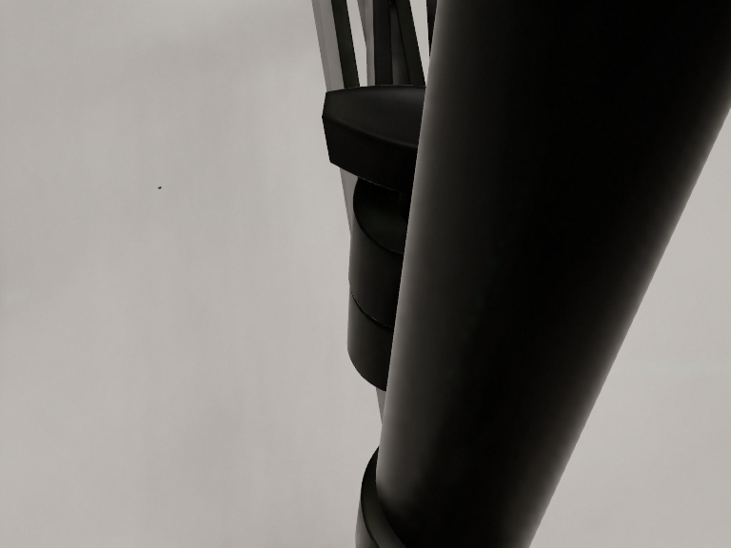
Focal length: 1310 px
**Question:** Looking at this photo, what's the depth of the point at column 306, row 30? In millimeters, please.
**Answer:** About 559 millimetres

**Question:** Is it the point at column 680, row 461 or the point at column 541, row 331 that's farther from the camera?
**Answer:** The point at column 680, row 461

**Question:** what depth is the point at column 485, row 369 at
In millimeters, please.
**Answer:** About 173 millimetres

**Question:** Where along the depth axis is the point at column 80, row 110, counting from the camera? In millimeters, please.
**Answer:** About 532 millimetres

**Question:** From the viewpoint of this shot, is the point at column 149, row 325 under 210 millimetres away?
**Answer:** No

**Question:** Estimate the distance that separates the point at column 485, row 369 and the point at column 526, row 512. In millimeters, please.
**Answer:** About 51 millimetres

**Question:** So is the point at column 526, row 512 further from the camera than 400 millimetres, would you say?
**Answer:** No

